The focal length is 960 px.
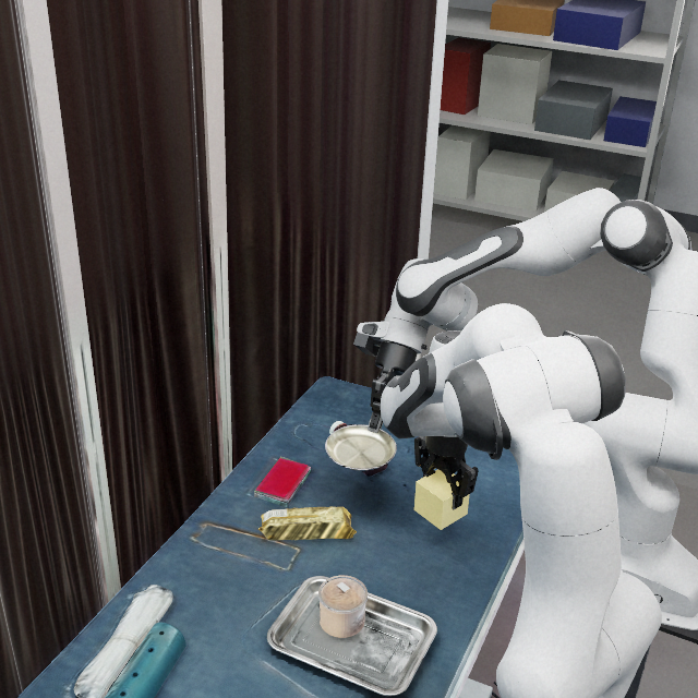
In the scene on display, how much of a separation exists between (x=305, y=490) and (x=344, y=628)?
39.3 cm

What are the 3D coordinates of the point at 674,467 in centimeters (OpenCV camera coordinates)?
(52.2, 19.0, 154.1)

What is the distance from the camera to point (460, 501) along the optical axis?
1.722 meters

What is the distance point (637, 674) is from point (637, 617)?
64.6cm

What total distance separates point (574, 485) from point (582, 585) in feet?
0.410

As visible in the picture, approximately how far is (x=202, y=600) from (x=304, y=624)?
0.618ft

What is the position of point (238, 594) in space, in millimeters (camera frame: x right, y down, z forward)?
(-195, 434, 1695)

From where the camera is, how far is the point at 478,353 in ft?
3.961

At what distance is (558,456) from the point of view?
105.5 cm

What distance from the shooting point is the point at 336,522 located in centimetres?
180.1

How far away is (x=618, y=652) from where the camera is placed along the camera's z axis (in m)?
1.147

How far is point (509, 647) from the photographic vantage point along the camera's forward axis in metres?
1.144

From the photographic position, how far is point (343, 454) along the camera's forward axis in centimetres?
181.7

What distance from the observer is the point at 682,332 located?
4.991 ft

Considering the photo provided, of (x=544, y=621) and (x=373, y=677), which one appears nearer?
(x=544, y=621)

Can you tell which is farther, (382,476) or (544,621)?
(382,476)

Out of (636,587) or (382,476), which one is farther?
(382,476)

